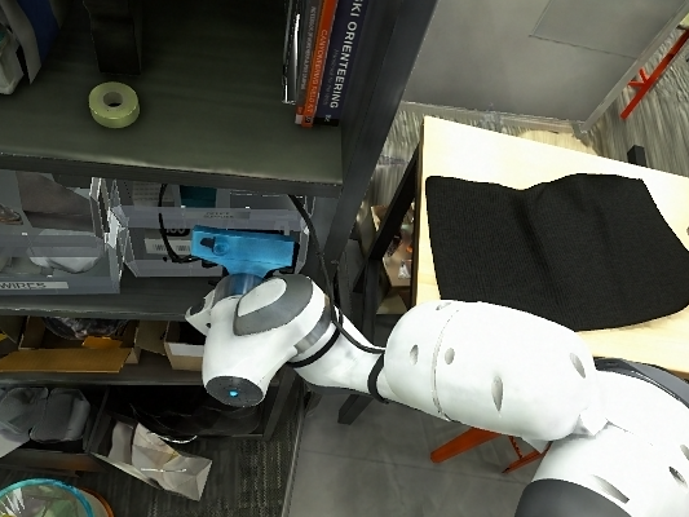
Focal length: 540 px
<question>As seen in the photo, which lies farther from the camera: the stool seen at (x=454, y=449) or the black cloth seen at (x=570, y=224)?</question>
<answer>stool</answer>
<question>As seen in the photo, which lies farther from the camera: the spot at pixel (x=471, y=468) or the whitish bag seen at (x=124, y=432)?</question>
<answer>spot at pixel (x=471, y=468)</answer>
<question>As seen in the photo, which lies farther from the camera: the spot at pixel (x=100, y=412) or the spot at pixel (x=168, y=495)?</question>
<answer>spot at pixel (x=168, y=495)</answer>
<question>As seen in the photo, which lies farther from the camera: the spot at pixel (x=334, y=142) or the spot at pixel (x=477, y=414)?</question>
<answer>spot at pixel (x=334, y=142)</answer>
